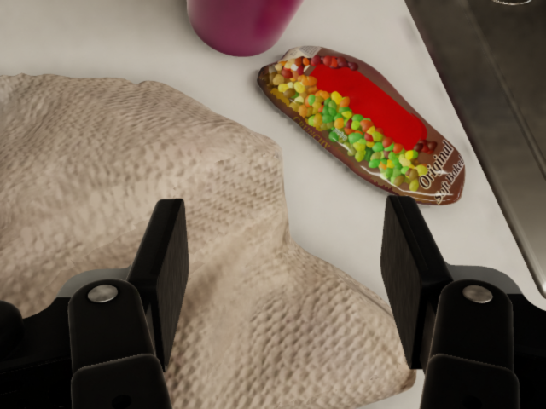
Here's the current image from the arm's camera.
The distance from the camera to the snack packet at (358, 108) is 322 mm.
The distance from the camera to point (424, 390) is 76 mm.
Between point (47, 310) and point (275, 74), the nearer to the camera turns out to be point (47, 310).
In camera coordinates, point (252, 255) has a depth of 256 mm.
The z-distance from the camera to point (482, 318) is 94 mm.
The range from the camera to point (519, 99) is 533 mm.
